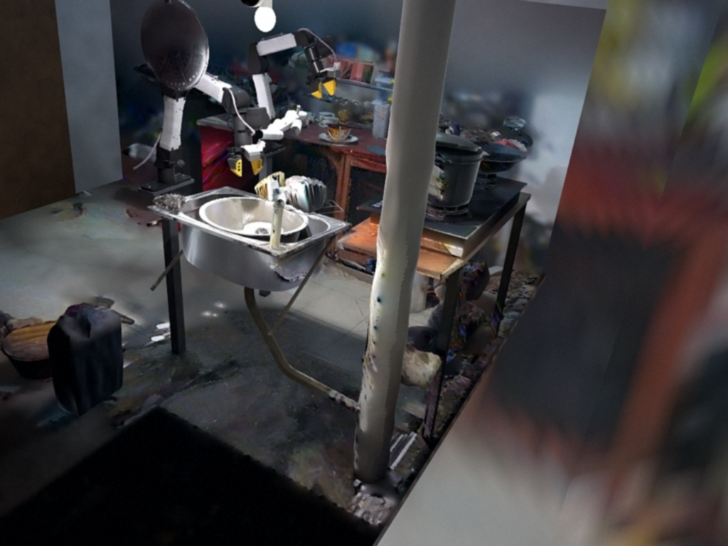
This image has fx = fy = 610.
the point at (x=494, y=257)/the point at (x=187, y=224) farther from lens = The point at (x=494, y=257)
range offset the point at (x=393, y=33) behind the dark pot lid near (x=441, y=139) = 1.5 meters
the dark pot lid near (x=441, y=139) / the dark grey disc near (x=173, y=62) distance = 0.8 meters
viewer distance to the dark grey disc near (x=173, y=62) = 1.8 meters
range to the point at (x=274, y=185) = 1.8 meters
distance camera to the point at (x=210, y=277) = 3.3 meters
est. distance the point at (x=274, y=185) to the point at (x=494, y=257) = 2.2 meters
